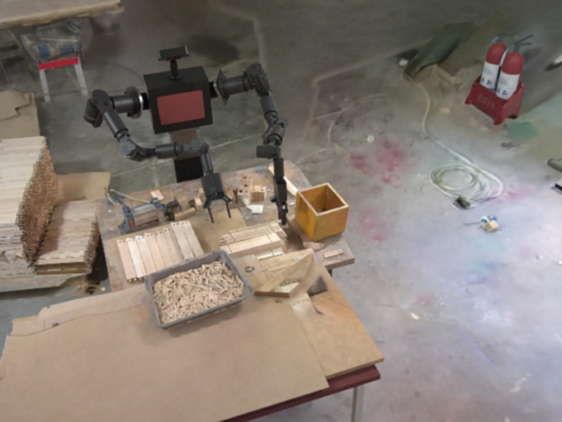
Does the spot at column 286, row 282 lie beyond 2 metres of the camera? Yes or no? yes
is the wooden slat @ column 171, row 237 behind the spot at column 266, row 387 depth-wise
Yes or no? yes
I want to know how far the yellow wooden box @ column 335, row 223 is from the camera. 3.15 metres
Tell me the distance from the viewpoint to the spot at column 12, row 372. 2.50 metres
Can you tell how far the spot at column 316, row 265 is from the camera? 2.93 metres
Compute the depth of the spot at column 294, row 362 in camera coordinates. 2.52 metres
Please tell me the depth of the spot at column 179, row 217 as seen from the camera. 3.31 metres
